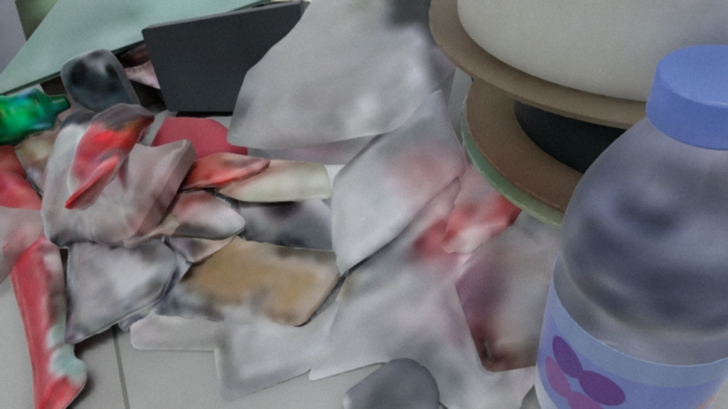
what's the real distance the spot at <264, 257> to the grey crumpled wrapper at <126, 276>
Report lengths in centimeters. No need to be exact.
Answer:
roughly 7 centimetres
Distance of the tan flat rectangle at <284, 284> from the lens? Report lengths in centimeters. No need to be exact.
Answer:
roughly 30 centimetres
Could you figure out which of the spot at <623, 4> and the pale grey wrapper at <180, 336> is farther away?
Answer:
the pale grey wrapper at <180, 336>
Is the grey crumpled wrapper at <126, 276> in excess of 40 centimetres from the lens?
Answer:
no
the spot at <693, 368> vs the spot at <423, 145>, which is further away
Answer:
the spot at <423, 145>
